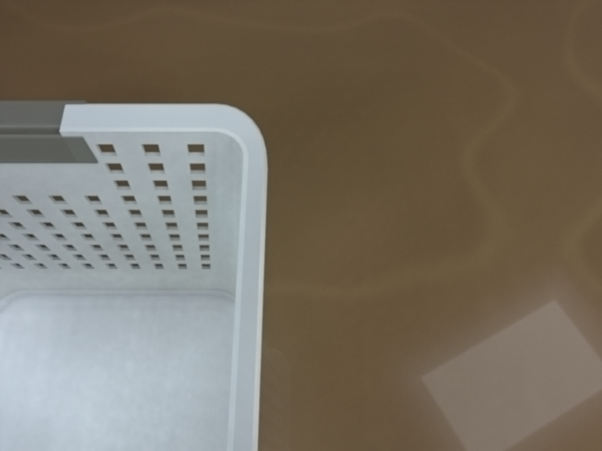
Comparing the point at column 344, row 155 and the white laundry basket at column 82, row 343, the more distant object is the point at column 344, row 155.
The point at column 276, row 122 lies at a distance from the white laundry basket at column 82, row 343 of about 26.1 cm.
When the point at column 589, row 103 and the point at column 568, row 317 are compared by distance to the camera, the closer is the point at column 568, row 317.
